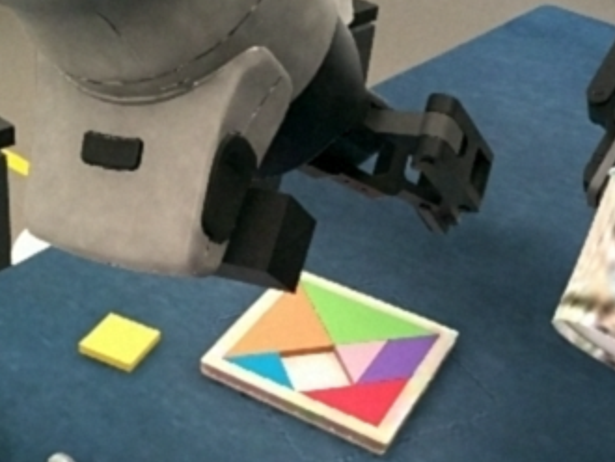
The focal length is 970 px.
- Find the distance between the green triangle tile at (x=343, y=310) and the camera. Use m. Leave out the unit.
= 0.627
- Could you estimate how far the purple parallelogram tile at (x=394, y=358) is from the camera? Use m. Leave out the unit.
= 0.592
- From the camera, how far is the tangram puzzle tray at (x=248, y=382)? Use m. Leave out the unit.
= 0.557
